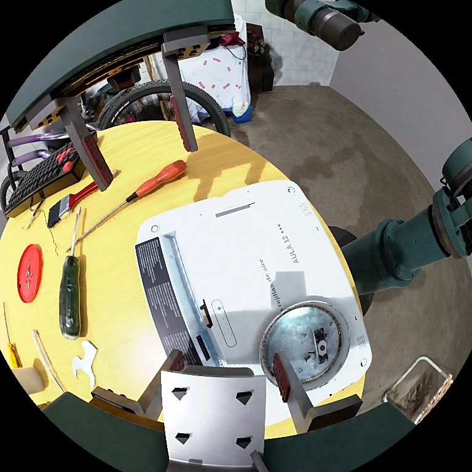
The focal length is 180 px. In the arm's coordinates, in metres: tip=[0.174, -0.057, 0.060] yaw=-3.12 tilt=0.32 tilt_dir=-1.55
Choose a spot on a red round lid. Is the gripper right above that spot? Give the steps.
Red round lid: at (32, 254)
Where the gripper would land: (229, 352)
Gap right in the image: about -0.401 m
Gap up in the image: about 0.085 m
Image right, in the arm's axes = (cos(yaw), sin(yaw)) = (cos(-3.12), sin(-3.12)) = (-1.000, -0.022)
Image up, in the arm's axes = (-sin(yaw), cos(yaw)) = (0.022, -1.000)
Move = gap right * image right + gap up * image up = -0.401 * (-1.000, -0.022) + 0.085 * (0.022, -1.000) = (0.403, -0.076) m
New position = tip + move = (0.174, -0.057) + (0.403, -0.076) = (0.577, -0.133) m
Distance to move = sqrt(0.403^2 + (-0.076)^2) = 0.410 m
Lined up (within 0.02 m)? 0.410 >= 0.02, so no
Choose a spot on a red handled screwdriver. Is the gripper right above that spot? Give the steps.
Red handled screwdriver: at (171, 173)
Where the gripper would land: (229, 352)
Gap right in the image: about -0.082 m
Gap up in the image: about 0.207 m
Image right, in the arm's axes = (cos(yaw), sin(yaw)) = (cos(-3.12), sin(-3.12)) = (-1.000, -0.022)
Image up, in the arm's axes = (-sin(yaw), cos(yaw)) = (0.022, -1.000)
Move = gap right * image right + gap up * image up = -0.082 * (-1.000, -0.022) + 0.207 * (0.022, -1.000) = (0.087, -0.205) m
New position = tip + move = (0.174, -0.057) + (0.087, -0.205) = (0.261, -0.262) m
Distance to move = sqrt(0.087^2 + (-0.205)^2) = 0.223 m
Lined up (within 0.02 m)? 0.223 >= 0.02, so no
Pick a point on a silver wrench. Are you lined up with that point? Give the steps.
Silver wrench: at (82, 364)
Where the gripper would land: (229, 352)
Gap right in the image: about -0.206 m
Gap up in the image: about -0.067 m
Image right, in the arm's axes = (cos(yaw), sin(yaw)) = (cos(-3.12), sin(-3.12)) = (-1.000, -0.022)
Image up, in the arm's axes = (-sin(yaw), cos(yaw)) = (0.022, -1.000)
Move = gap right * image right + gap up * image up = -0.206 * (-1.000, -0.022) + (-0.067) * (0.022, -1.000) = (0.205, 0.072) m
New position = tip + move = (0.174, -0.057) + (0.205, 0.072) = (0.379, 0.015) m
Distance to move = sqrt(0.205^2 + 0.072^2) = 0.217 m
Lined up (within 0.02 m)? 0.217 >= 0.02, so no
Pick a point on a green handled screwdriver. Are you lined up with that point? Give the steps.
Green handled screwdriver: at (70, 278)
Where the gripper would land: (229, 352)
Gap right in the image: about -0.214 m
Gap up in the image: about 0.056 m
Image right, in the arm's axes = (cos(yaw), sin(yaw)) = (cos(-3.12), sin(-3.12)) = (-1.000, -0.022)
Image up, in the arm's axes = (-sin(yaw), cos(yaw)) = (0.022, -1.000)
Move = gap right * image right + gap up * image up = -0.214 * (-1.000, -0.022) + 0.056 * (0.022, -1.000) = (0.215, -0.051) m
New position = tip + move = (0.174, -0.057) + (0.215, -0.051) = (0.389, -0.108) m
Distance to move = sqrt(0.215^2 + (-0.051)^2) = 0.221 m
Lined up (within 0.02 m)? 0.221 >= 0.02, so no
